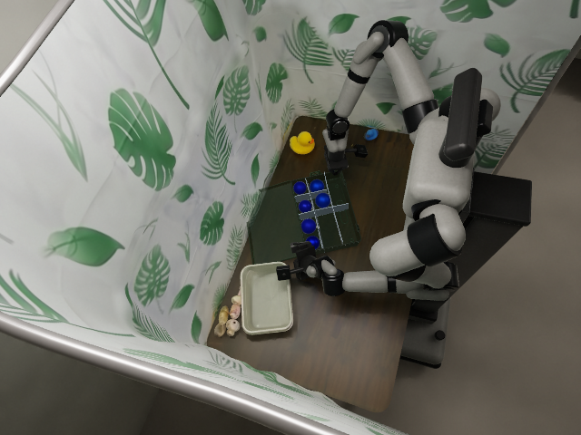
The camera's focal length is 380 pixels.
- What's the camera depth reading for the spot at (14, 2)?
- Approx. 0.84 m
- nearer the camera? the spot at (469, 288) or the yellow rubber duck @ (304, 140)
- The yellow rubber duck @ (304, 140)
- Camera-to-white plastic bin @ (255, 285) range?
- Approx. 1.32 m
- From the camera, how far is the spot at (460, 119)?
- Approx. 0.63 m
